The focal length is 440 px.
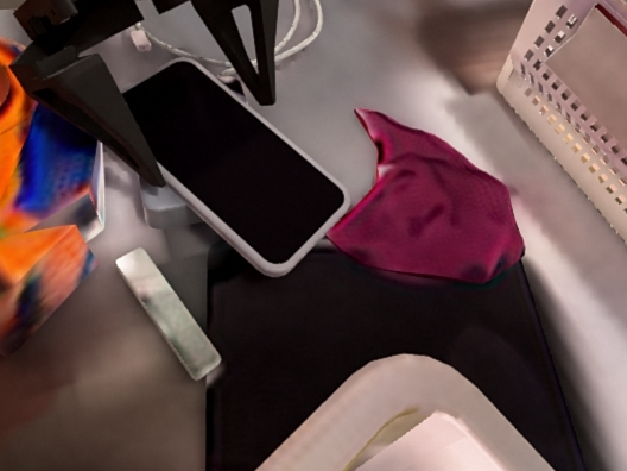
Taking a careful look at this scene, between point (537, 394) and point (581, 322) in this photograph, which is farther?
point (581, 322)

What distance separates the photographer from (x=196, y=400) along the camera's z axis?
0.23m

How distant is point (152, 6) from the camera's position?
35.0 centimetres

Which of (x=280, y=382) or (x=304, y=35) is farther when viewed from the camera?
(x=304, y=35)

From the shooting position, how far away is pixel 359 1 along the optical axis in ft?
1.38

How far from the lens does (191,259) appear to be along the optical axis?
10.54 inches

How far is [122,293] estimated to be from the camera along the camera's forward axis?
0.25 metres

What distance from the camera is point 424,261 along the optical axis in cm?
29.7

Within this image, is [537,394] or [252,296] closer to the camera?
[252,296]

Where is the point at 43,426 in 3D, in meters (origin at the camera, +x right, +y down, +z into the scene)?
(-0.135, 0.095, 0.211)

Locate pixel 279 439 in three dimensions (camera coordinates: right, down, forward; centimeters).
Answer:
(-1.9, 11.0, 23.6)

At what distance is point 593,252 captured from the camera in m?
0.36

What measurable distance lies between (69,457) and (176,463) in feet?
0.17

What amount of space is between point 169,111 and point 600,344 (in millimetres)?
333

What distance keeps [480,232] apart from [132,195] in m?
0.24

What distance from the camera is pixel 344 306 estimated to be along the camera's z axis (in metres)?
0.28

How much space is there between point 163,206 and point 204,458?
13.8 cm
